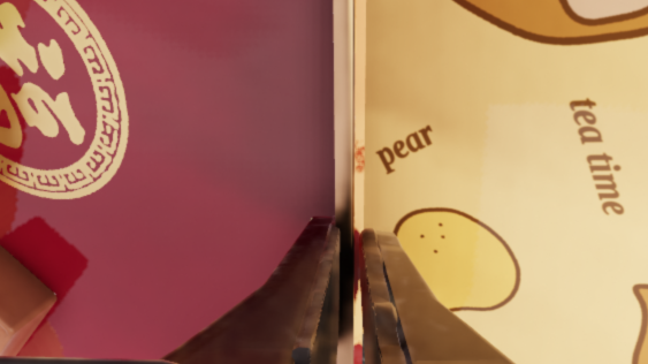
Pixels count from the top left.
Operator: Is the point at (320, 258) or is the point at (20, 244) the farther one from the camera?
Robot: the point at (20, 244)
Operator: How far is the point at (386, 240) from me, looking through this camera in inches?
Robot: 5.5 inches
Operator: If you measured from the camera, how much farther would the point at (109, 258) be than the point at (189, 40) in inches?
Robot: 1.6 inches
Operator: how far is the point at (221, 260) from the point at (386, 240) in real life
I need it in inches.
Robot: 1.9 inches
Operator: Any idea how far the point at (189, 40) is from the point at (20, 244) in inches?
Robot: 3.1 inches
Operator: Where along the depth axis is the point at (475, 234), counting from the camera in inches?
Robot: 7.4 inches
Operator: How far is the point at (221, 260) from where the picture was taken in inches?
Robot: 7.0 inches
